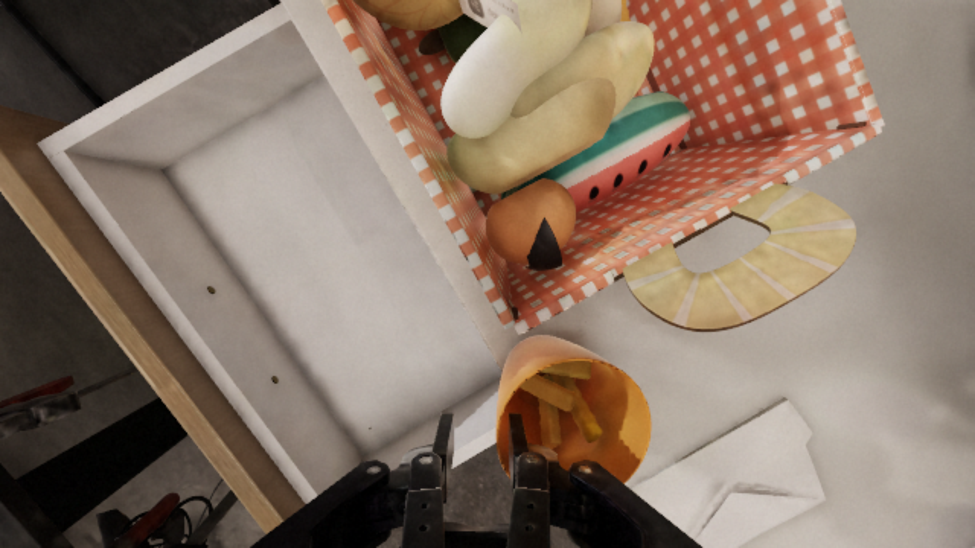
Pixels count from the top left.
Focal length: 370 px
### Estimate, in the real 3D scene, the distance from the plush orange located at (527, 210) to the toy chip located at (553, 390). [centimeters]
I'd say 11.7 cm.

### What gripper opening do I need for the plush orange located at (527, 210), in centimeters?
Looks like 3.9 cm.

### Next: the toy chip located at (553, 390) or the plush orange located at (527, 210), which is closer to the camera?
The plush orange is nearer.

